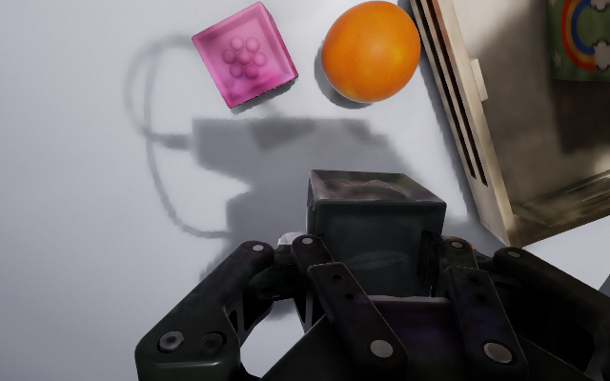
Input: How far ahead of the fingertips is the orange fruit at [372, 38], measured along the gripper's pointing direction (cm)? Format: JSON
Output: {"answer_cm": 7.1}
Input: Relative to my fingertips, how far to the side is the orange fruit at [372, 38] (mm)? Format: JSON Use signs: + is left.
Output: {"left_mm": -13}
